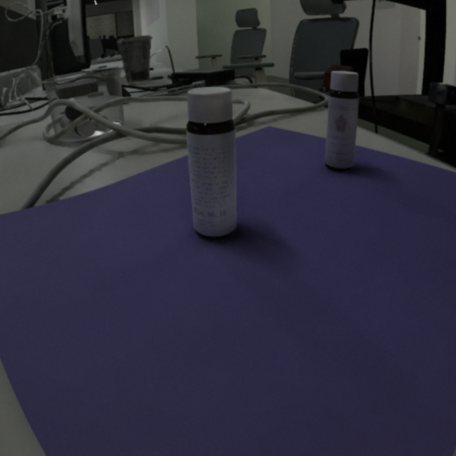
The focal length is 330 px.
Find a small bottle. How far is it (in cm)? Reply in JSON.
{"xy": [211, 199], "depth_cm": 16.0}
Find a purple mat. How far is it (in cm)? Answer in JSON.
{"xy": [325, 390], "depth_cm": 8.9}
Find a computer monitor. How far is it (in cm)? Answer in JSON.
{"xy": [72, 15], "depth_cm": 90.4}
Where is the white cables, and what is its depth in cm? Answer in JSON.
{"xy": [81, 119], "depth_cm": 34.5}
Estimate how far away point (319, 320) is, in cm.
11.8
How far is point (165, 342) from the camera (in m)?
0.112
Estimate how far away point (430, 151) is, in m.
0.348
